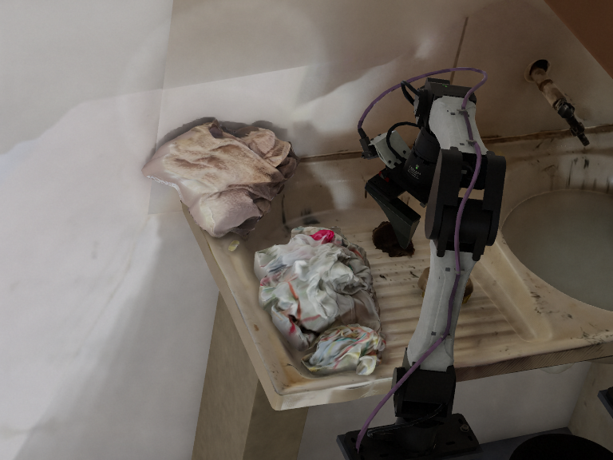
**What's the camera's distance to the beige towel located at (229, 164) (m)?**
2.43 m

**Which one's further back, the spot at pixel (307, 261) or the spot at pixel (437, 172)?**
The spot at pixel (307, 261)

**Is the gap between the camera and the wall tap located at (539, 73) smaller than 1.3 m? Write 1 for yes and 0 for no.**
0

**Which of the spot at pixel (430, 138) and the spot at pixel (266, 215) is at the greater distance from the camera?**
The spot at pixel (266, 215)

**How far does the spot at pixel (460, 143) lie from the point of view of this shot (m)?**
1.98 m

